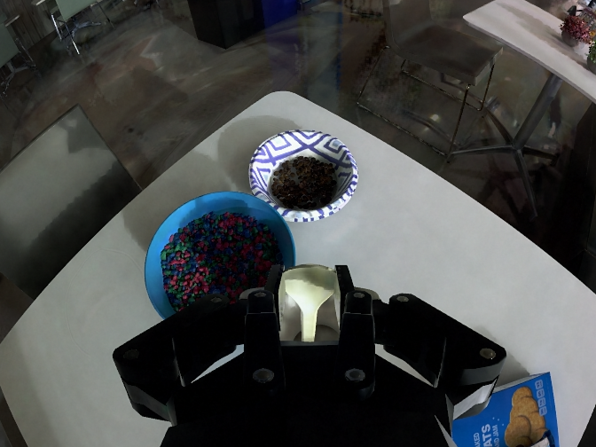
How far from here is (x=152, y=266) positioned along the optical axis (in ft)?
1.112

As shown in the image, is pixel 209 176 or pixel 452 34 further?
pixel 452 34

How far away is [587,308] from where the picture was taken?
1.048 feet

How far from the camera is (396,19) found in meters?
1.150

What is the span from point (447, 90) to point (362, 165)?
164.6 cm

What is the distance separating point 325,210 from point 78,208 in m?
0.575

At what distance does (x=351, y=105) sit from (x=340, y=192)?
4.499 ft

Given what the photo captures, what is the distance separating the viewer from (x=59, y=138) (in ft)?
1.617

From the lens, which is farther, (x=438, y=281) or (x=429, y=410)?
(x=438, y=281)

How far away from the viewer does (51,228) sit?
563 millimetres

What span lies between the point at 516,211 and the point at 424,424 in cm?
156.3

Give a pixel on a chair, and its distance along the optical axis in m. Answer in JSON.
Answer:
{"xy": [471, 55], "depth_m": 1.127}

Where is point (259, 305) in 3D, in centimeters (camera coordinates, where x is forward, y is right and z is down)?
(12.6, -1.6, 3.4)

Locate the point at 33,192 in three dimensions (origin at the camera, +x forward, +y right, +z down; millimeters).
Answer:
(498, -565, -62)

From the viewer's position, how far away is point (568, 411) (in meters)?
0.255

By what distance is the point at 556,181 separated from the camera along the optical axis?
1303 millimetres

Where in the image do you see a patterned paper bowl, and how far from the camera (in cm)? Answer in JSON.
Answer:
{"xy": [279, 151], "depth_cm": 45.4}

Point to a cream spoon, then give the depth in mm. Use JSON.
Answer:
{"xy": [306, 281], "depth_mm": 188}

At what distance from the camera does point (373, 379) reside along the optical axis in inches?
3.02
